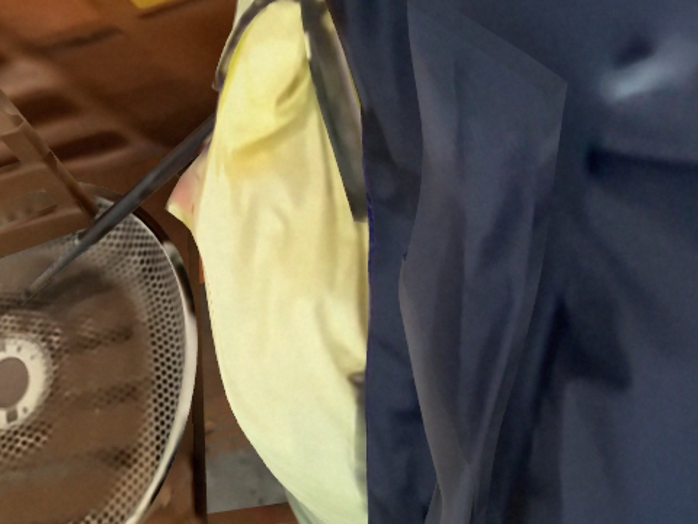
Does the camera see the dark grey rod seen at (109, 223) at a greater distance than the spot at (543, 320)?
Yes.

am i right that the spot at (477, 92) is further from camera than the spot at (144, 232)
No.

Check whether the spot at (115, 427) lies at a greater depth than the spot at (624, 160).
Yes.

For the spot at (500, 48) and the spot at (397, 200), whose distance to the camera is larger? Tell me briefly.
The spot at (397, 200), by depth.

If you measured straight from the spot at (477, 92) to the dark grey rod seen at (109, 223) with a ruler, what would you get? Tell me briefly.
About 62.2 centimetres.

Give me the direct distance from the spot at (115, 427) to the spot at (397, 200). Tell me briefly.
~48.3 centimetres

